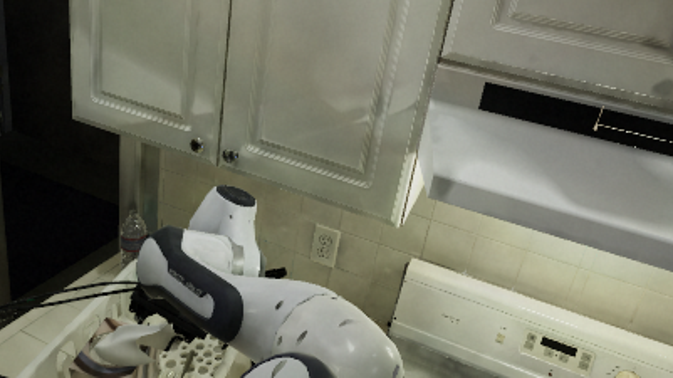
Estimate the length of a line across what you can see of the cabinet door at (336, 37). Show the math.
Physical size ≈ 37.2 cm
Edges: (231, 13), (437, 61)
Apparent size = sqrt((437 - 231)^2 + (61 - 13)^2) = 212 px
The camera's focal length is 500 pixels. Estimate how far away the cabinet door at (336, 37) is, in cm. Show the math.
Depth = focal length * physical size / apparent size = 500 * 37.2 / 212 = 87.7 cm
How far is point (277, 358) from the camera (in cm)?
39.3
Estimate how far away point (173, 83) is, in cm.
97.8
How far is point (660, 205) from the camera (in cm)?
62.9
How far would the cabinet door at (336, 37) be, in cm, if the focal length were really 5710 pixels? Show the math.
Depth = focal length * physical size / apparent size = 5710 * 37.2 / 212 = 1001.9 cm
